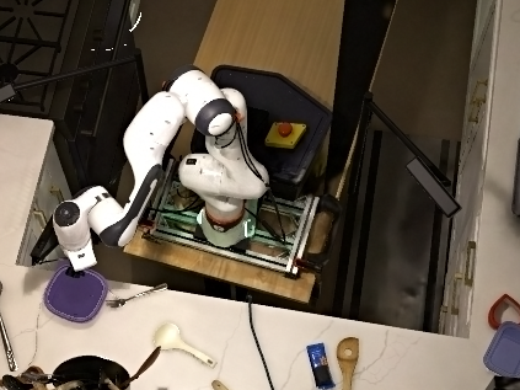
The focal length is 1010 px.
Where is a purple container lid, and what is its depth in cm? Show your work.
Position in the image: (69, 294)
Endpoints: (49, 281), (101, 305)
Span in pixels = sqrt((101 - 49)^2 + (305 - 281)^2) = 57 px
True span ≈ 17.2 cm
Distance = focal length * true span / span in pixels = 1010 * 17.2 / 57 = 304.8 cm
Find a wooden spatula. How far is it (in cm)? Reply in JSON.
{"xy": [346, 368], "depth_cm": 281.6}
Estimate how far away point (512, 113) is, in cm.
312.7
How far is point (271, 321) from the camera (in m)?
2.89
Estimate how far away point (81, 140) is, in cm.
340.6
